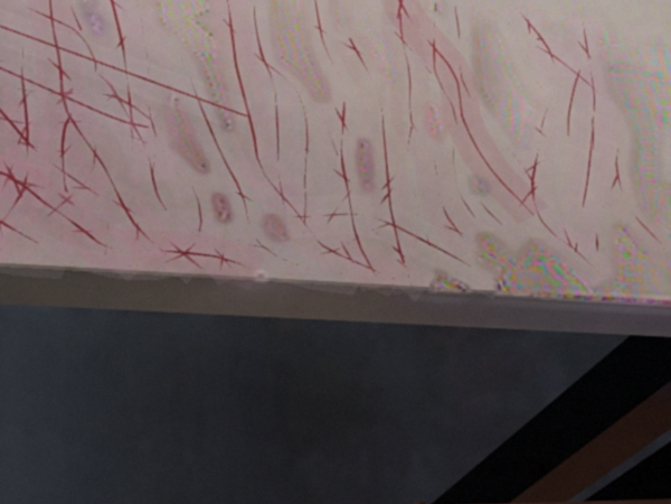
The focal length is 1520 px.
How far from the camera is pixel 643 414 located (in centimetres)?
87.2

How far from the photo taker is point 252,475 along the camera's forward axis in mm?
1193

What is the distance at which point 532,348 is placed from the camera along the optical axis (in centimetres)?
132.1

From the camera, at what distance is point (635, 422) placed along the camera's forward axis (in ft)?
2.90

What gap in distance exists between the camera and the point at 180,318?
48.53 inches

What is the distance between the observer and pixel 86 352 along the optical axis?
1.20 meters

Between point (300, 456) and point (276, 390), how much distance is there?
0.06 metres

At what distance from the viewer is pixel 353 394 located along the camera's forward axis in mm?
1250

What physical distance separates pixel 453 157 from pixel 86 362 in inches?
30.64

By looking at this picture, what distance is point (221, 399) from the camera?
3.979 feet

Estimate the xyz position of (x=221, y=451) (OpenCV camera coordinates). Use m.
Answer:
(-0.088, 0.155, 1.194)

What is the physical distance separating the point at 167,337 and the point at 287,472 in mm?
143

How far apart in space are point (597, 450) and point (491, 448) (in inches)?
13.57

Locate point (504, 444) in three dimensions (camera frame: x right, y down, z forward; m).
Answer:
(0.113, 0.128, 1.023)

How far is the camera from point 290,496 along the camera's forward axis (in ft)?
3.92

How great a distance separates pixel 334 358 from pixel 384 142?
0.82 metres

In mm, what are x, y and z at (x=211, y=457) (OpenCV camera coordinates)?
(-96, 159, 1189)
